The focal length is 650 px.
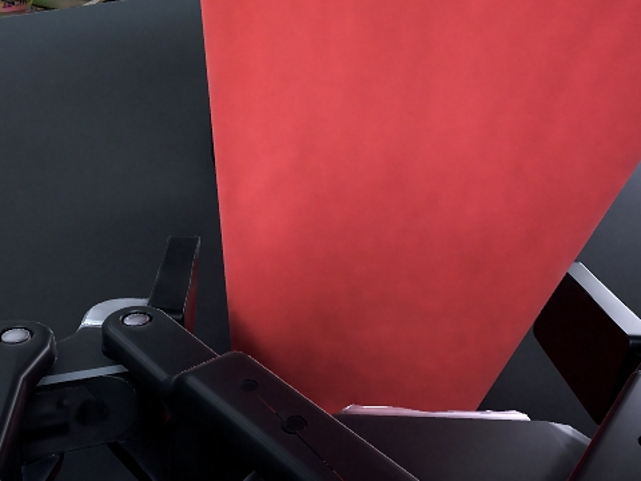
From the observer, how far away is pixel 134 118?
0.939 ft

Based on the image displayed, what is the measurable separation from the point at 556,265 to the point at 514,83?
0.04 metres

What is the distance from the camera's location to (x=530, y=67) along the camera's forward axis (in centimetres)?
7.6

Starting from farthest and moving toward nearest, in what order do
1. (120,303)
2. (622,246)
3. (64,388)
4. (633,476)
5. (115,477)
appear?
(622,246)
(115,477)
(120,303)
(64,388)
(633,476)

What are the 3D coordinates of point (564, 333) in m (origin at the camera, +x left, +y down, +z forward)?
(-0.056, 0.021, 0.153)

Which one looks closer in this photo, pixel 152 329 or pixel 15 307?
pixel 152 329

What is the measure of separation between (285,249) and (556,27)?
53 mm

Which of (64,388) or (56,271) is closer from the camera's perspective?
(64,388)

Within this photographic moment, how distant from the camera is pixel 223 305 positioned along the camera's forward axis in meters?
0.20

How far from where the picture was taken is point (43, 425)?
105mm

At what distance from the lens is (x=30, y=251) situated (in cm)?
21.2

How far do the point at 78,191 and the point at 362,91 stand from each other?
18.5 cm

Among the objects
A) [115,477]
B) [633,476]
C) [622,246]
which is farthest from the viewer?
[622,246]

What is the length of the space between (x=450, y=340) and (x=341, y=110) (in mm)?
49

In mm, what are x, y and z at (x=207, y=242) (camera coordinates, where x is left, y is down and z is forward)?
(40, 1, 227)

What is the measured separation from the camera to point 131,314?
117 mm

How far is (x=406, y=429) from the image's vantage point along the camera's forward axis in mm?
96

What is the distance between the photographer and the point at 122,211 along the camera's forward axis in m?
0.23

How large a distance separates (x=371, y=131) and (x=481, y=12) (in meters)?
0.02

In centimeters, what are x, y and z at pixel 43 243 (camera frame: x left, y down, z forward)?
(9.3, 0.1, 21.6)

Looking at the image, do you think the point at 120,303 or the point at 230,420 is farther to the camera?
the point at 120,303

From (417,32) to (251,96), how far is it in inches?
1.12

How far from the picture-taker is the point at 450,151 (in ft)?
0.28
